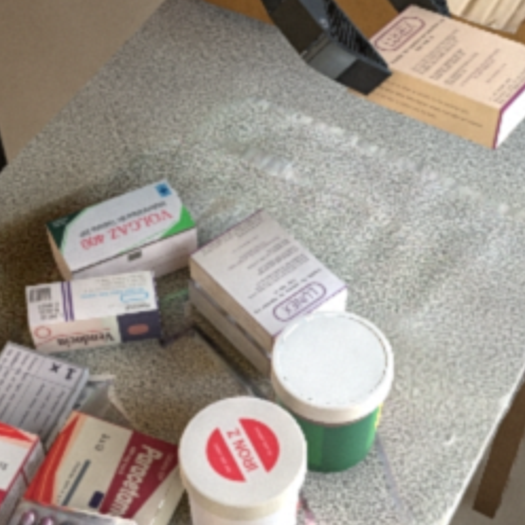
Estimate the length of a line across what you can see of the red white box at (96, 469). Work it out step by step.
Real span ≈ 9.6 cm
Edges: (51, 446), (175, 509)
Span in pixels = sqrt((175 - 51)^2 + (509 - 446)^2) = 139 px
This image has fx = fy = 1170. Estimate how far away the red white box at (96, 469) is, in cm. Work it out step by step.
Depth = focal length * real span / span in pixels = 1170 * 9.6 / 139 = 80.8 cm
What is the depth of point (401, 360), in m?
0.89
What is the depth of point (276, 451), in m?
0.74
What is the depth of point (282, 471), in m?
0.73
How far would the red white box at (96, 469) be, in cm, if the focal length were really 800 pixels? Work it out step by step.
Depth = focal length * real span / span in pixels = 800 * 9.6 / 139 = 55.3 cm
